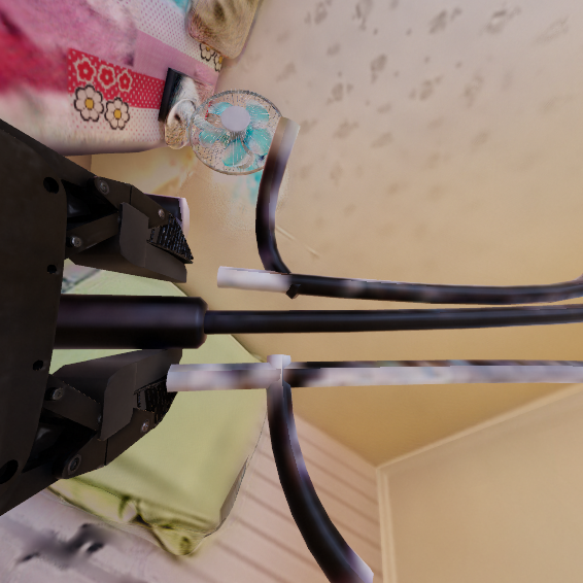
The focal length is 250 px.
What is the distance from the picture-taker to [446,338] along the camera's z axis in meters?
1.39

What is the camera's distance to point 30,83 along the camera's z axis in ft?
1.55

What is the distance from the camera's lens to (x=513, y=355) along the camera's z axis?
134.9 centimetres

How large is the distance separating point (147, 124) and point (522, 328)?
6.049 feet

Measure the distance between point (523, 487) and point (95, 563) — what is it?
6.803 ft

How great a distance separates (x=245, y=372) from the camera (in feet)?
0.48

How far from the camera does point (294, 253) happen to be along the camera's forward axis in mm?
1324

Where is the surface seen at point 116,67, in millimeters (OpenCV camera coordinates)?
(-472, -604, 603)

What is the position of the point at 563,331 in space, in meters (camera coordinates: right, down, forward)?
(1.268, 0.177, 1.220)

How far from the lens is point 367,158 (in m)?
1.01

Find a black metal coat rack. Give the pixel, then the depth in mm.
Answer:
(326,553), 117 mm

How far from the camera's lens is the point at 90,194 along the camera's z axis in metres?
0.09

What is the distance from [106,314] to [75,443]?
6.8 centimetres

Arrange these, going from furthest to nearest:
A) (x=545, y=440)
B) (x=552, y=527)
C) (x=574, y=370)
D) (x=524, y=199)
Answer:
1. (x=545, y=440)
2. (x=552, y=527)
3. (x=524, y=199)
4. (x=574, y=370)

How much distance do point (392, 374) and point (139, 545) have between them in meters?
1.77

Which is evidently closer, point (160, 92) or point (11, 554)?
point (160, 92)

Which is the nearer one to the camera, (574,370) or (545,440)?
(574,370)

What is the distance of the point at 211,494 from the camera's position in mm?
1158
